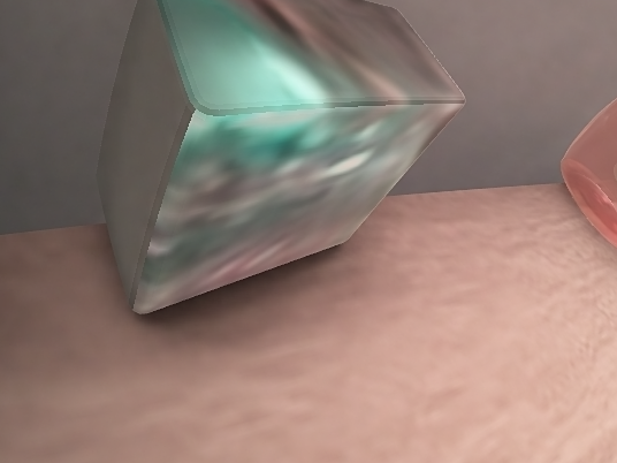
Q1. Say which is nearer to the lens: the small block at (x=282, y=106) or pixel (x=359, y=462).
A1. The small block at (x=282, y=106)

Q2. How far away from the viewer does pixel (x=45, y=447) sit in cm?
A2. 7.1 centimeters

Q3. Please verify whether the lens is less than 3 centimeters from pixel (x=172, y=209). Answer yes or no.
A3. No

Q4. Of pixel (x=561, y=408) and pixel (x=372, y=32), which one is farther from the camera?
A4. Pixel (x=561, y=408)

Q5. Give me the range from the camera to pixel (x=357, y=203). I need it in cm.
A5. 11.0 centimeters

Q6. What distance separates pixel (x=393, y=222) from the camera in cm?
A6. 14.9 centimeters

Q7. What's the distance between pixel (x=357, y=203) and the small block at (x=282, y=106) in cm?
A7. 5.1 centimeters

